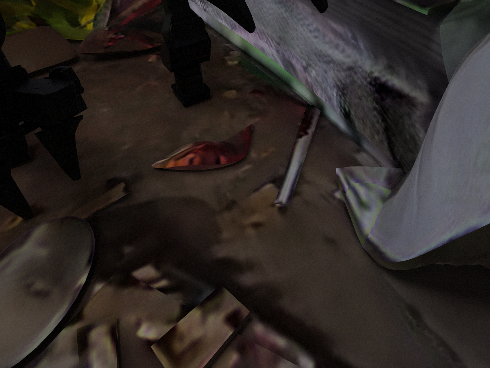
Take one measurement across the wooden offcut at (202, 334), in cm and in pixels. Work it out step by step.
True size ≈ 6.0 cm
Opposite edges: (185, 315), (219, 353)
Size in the image = √((219 − 185)² + (353 − 315)²) = 51 px
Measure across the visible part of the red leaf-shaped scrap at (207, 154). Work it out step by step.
True size ≈ 16.0 cm
Opposite edges: (163, 168), (250, 141)
Size in the image = √((250 − 163)² + (168 − 141)²) = 91 px
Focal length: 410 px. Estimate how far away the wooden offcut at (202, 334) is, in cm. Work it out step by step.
Distance = focal length × true size ÷ size in the image = 410 × 6.0 ÷ 51 = 48.2 cm
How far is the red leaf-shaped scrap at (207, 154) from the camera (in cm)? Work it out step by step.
Distance = focal length × true size ÷ size in the image = 410 × 16.0 ÷ 91 = 72.1 cm
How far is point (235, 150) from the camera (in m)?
0.71
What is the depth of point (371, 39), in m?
0.61
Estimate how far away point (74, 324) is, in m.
0.50
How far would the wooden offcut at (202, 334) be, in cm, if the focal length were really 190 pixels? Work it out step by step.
Distance = focal length × true size ÷ size in the image = 190 × 6.0 ÷ 51 = 22.4 cm
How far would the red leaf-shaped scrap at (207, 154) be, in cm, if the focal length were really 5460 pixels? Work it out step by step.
Distance = focal length × true size ÷ size in the image = 5460 × 16.0 ÷ 91 = 960.0 cm
